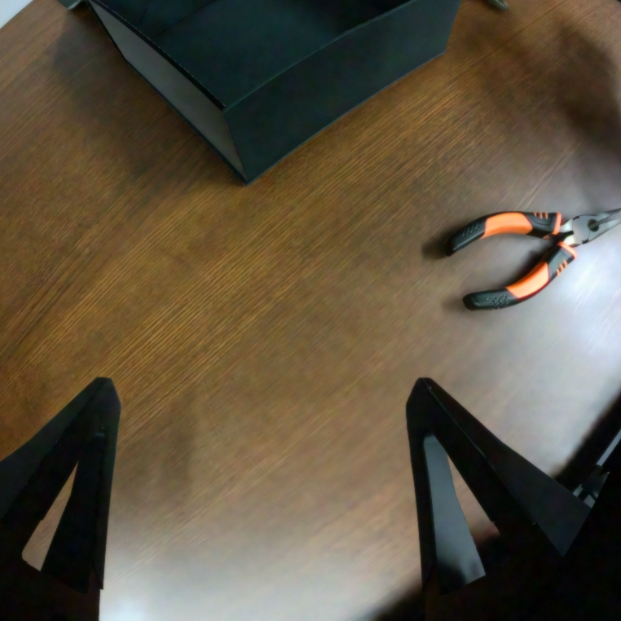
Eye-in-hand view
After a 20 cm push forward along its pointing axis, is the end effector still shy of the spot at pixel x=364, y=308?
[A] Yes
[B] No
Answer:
[B] No
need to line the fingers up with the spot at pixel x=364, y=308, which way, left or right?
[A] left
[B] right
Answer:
[B] right
